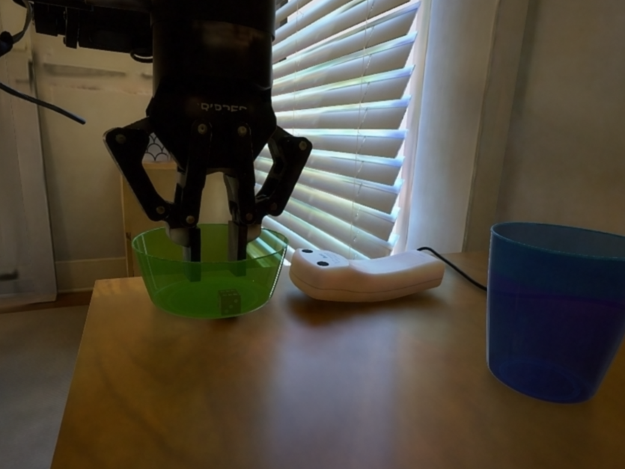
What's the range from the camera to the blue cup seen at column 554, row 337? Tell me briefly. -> Close to 21.0 centimeters.
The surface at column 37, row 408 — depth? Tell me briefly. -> About 133.1 centimeters from the camera.
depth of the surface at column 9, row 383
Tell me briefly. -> About 145.2 centimeters.
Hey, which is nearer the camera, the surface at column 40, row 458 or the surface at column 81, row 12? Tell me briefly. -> Going with the surface at column 81, row 12.
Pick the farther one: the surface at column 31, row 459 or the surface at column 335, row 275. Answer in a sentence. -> That's the surface at column 31, row 459.
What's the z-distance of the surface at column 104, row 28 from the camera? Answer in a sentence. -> I'd say 29.3 centimeters.
